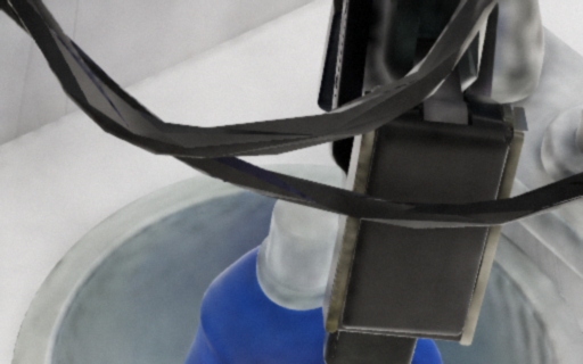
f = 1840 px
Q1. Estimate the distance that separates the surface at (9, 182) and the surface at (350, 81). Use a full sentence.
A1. The surface at (350, 81) lies at a distance from the surface at (9, 182) of about 0.18 meters.

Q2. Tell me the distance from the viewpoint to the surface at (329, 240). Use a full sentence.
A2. In this image, the depth of the surface at (329, 240) is roughly 0.47 meters.

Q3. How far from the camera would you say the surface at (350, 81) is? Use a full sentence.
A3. The camera is separated from the surface at (350, 81) by 0.42 meters.

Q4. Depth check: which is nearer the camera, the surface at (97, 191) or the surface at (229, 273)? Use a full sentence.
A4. The surface at (97, 191) and the surface at (229, 273) differ in depth, and the closer of them is the surface at (229, 273).

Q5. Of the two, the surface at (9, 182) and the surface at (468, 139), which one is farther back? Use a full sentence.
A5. Measured from the camera, the farther of the surface at (9, 182) and the surface at (468, 139) is the surface at (9, 182).

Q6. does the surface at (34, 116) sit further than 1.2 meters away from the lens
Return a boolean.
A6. False

